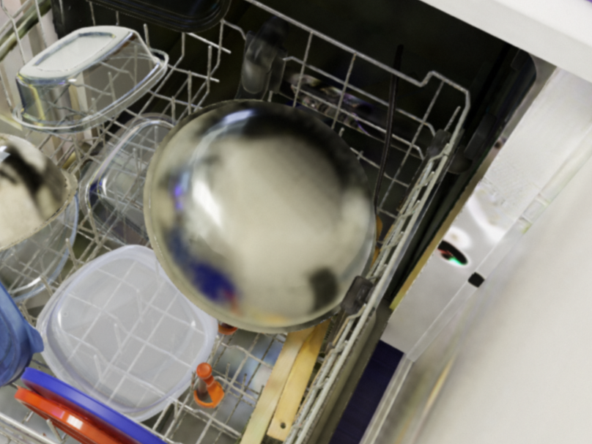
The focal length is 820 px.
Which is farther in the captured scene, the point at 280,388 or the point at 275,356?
the point at 275,356

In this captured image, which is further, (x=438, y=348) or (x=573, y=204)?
(x=438, y=348)

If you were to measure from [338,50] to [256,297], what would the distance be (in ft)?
3.106

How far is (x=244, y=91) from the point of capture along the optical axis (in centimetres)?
104.8

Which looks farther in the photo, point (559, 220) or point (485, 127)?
point (485, 127)

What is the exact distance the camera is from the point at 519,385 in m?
0.607

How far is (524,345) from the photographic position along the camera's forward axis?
661 millimetres

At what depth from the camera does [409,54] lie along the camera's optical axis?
66.15 inches

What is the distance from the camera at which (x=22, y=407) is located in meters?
1.197

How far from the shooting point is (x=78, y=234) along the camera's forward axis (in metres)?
1.328

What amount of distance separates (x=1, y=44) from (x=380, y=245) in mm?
752

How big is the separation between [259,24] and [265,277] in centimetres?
96.5

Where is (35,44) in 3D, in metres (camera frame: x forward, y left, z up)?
(1.167, 0.372, 0.254)

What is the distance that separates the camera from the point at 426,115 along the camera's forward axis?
38.04 inches

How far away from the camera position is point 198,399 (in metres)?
0.859

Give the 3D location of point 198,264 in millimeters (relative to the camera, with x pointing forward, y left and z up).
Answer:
(815, 97, -42)

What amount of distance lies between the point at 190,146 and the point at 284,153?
0.098 m
